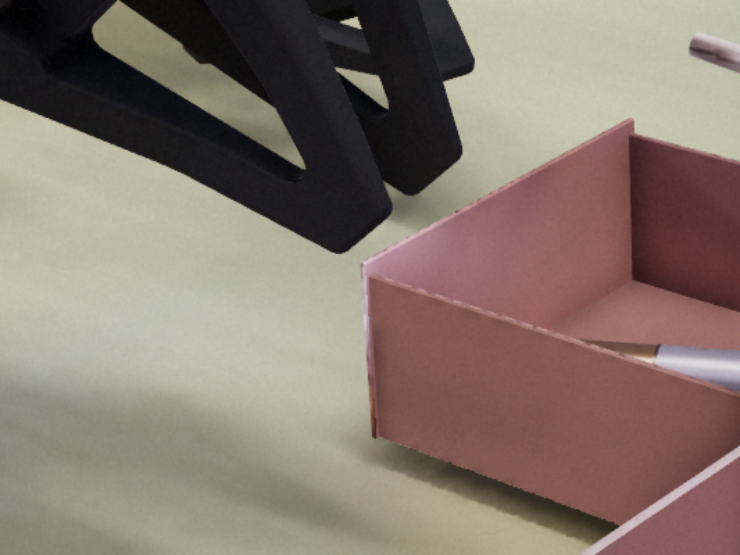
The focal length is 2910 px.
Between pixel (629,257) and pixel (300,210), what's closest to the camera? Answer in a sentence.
Of pixel (629,257) and pixel (300,210), the shallower in depth is pixel (300,210).
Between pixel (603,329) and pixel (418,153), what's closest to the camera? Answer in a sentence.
Of pixel (603,329) and pixel (418,153), the shallower in depth is pixel (418,153).
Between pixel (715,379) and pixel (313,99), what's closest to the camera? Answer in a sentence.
Of pixel (715,379) and pixel (313,99), the shallower in depth is pixel (313,99).
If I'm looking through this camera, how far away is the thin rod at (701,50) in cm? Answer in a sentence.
Measured from the camera, the thin rod at (701,50) is 50.7 centimeters away.
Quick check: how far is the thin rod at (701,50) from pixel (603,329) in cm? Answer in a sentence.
As the crow flies, the thin rod at (701,50) to pixel (603,329) is 14.6 centimeters.
